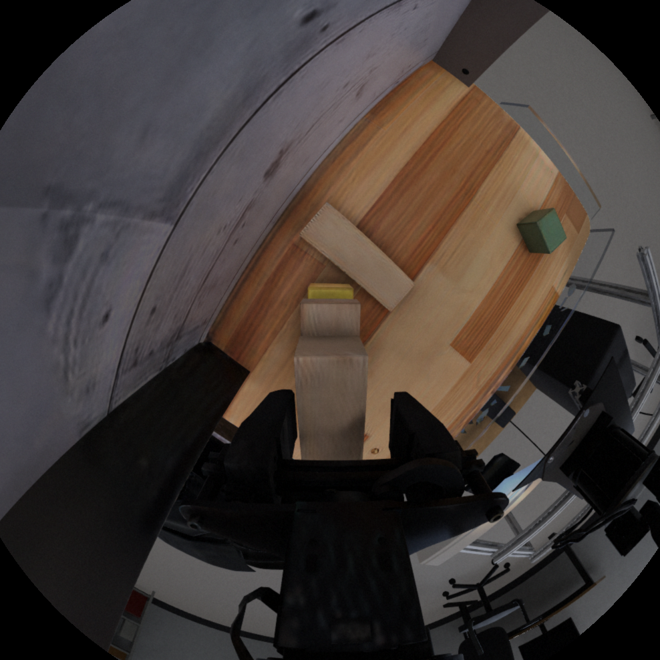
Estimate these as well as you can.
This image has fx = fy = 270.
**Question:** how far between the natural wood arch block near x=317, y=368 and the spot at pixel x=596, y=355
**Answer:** Straight line: 535 millimeters.

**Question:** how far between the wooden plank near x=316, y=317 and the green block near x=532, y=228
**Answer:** Straight line: 193 millimeters.

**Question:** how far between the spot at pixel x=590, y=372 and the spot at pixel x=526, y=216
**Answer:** Straight line: 365 millimeters.

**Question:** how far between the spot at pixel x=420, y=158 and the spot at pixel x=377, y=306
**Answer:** Straight line: 125 millimeters.

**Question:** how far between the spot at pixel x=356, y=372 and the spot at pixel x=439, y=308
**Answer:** Straight line: 131 millimeters.

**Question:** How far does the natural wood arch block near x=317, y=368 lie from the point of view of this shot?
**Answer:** It's 102 millimeters away.

